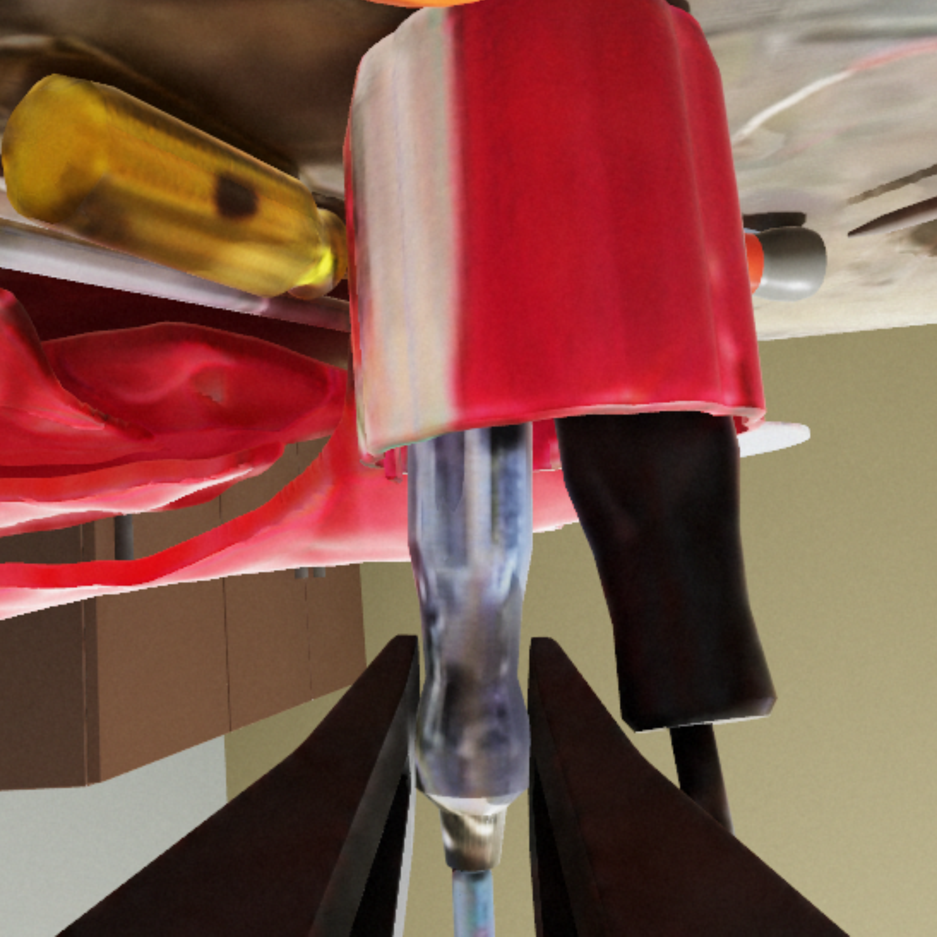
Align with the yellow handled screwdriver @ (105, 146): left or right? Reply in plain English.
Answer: Relative to the gripper, the yellow handled screwdriver @ (105, 146) is on the left.
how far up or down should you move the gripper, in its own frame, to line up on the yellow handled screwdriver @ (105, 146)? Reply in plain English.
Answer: Aligning the fingers with the yellow handled screwdriver @ (105, 146), as seen in the wrist camera, takes a vertical move of 6.3 cm up.
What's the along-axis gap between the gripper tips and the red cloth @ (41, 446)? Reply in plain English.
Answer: The red cloth lies ahead of the gripper tips, along the gripper axis, by 6.0 cm.
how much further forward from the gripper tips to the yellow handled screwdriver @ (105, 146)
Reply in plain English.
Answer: In the pointing direction, the distance still to close between the jaws and the yellow handled screwdriver @ (105, 146) is 1.6 cm.
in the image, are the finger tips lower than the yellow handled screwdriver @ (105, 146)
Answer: Yes.
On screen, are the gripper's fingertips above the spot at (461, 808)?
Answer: Yes.
